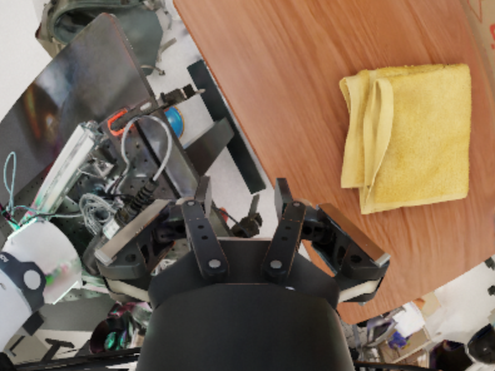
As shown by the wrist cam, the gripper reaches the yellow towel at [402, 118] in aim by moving up.
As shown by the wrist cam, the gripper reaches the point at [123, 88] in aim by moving up.
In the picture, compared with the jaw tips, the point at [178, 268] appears lower.
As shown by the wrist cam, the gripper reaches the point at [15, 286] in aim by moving down.
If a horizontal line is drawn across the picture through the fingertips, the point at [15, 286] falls below it.
